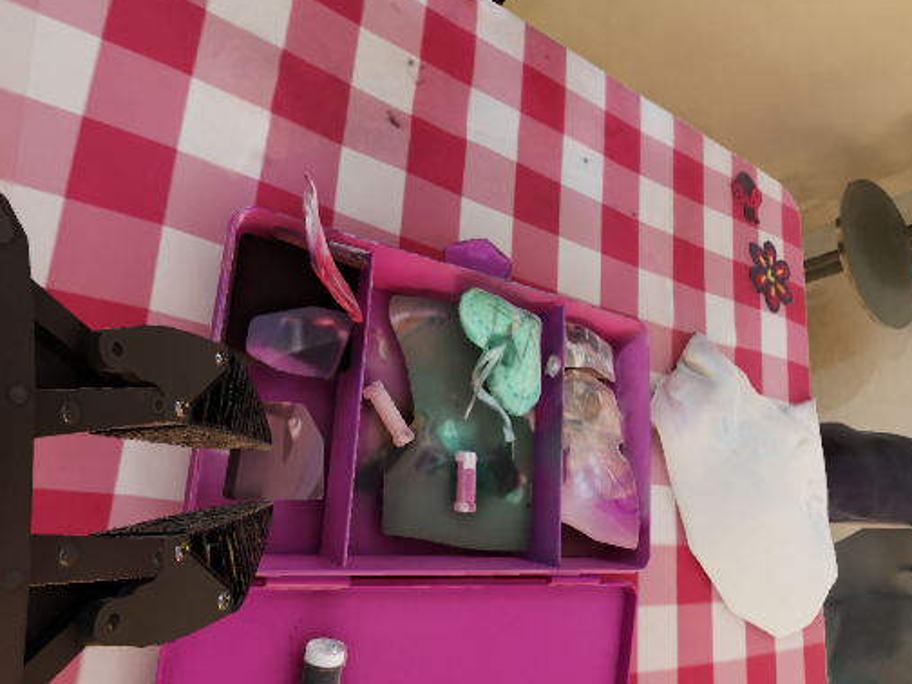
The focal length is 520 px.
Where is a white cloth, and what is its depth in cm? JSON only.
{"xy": [737, 451], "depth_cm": 43.6}
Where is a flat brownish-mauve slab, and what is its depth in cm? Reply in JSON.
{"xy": [292, 444], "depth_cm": 21.4}
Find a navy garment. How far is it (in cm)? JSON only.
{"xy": [876, 489], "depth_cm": 71.8}
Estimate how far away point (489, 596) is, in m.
0.307
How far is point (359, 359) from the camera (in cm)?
26.7
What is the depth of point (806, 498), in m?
0.477
